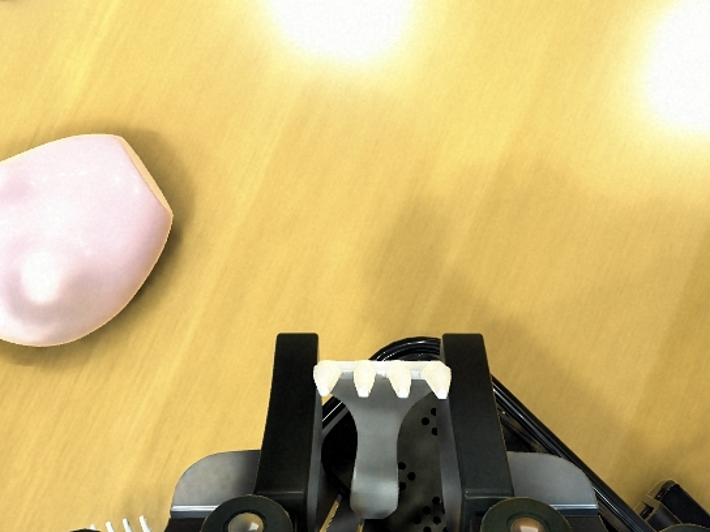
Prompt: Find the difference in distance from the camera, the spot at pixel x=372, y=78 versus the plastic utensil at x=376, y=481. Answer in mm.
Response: 103 mm

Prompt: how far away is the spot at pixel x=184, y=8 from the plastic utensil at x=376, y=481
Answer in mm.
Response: 195 mm

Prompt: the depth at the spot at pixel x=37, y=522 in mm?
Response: 294 mm

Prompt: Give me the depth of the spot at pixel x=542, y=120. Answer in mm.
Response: 301 mm

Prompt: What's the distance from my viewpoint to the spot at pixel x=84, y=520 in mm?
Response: 293 mm

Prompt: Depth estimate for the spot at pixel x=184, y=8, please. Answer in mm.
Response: 312 mm

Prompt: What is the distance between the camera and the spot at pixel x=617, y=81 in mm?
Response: 301 mm

